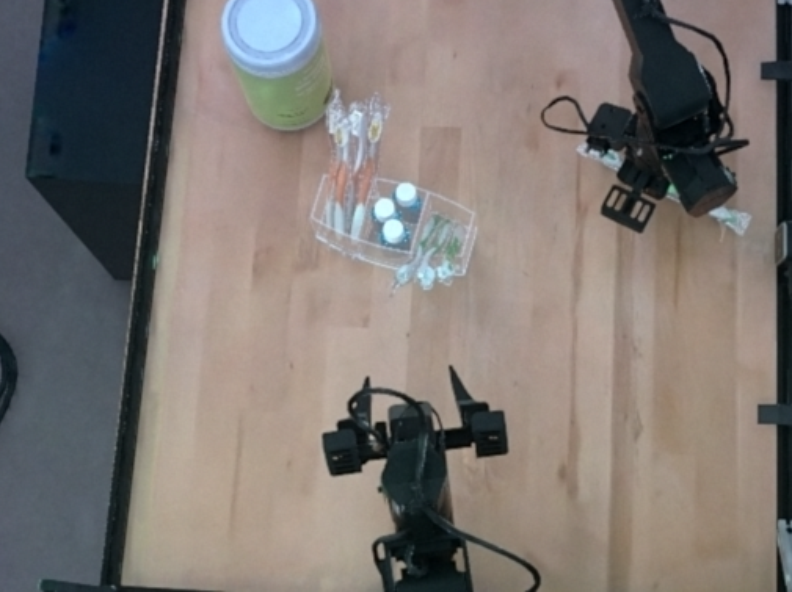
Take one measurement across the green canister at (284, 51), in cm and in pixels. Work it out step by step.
Physical span ≈ 10.4 cm
Endpoints: (235, 68), (324, 39)
Span in pixels = √((324 - 235)² + (68 - 39)²) = 94 px
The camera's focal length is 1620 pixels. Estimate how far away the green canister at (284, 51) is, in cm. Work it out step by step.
Depth = focal length · physical span / span in pixels = 1620 · 10.4 / 94 = 179.2 cm
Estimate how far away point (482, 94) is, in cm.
194.5
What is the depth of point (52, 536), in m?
2.648
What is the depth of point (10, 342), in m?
2.747
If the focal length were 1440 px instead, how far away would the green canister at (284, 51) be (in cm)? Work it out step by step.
Depth = focal length · physical span / span in pixels = 1440 · 10.4 / 94 = 159.3 cm
